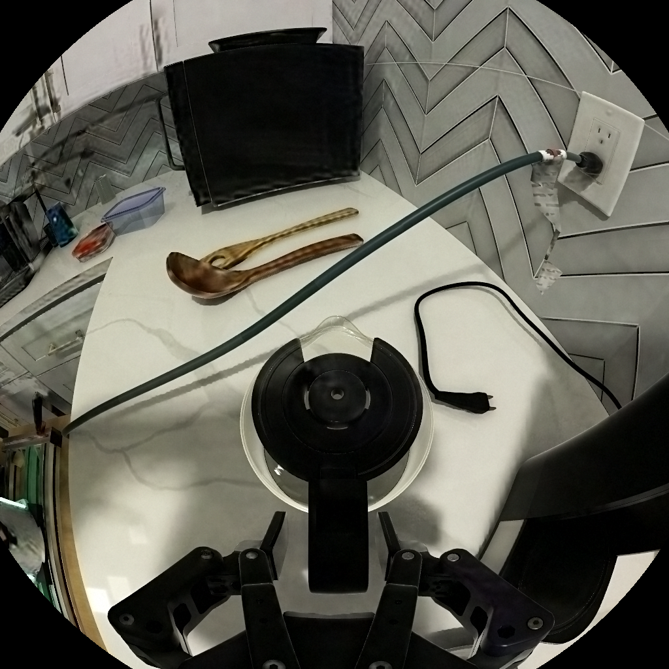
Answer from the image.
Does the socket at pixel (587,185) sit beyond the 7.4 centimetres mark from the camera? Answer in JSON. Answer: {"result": true}
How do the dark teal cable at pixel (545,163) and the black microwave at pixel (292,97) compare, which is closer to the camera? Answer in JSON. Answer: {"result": "dark teal cable"}
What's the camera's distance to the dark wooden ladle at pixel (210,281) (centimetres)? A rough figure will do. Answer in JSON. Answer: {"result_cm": 33}
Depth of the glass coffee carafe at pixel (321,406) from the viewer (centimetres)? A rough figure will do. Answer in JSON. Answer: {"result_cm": 13}
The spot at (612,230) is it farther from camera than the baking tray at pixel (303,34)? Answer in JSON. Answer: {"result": false}
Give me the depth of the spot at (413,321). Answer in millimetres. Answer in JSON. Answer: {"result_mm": 300}
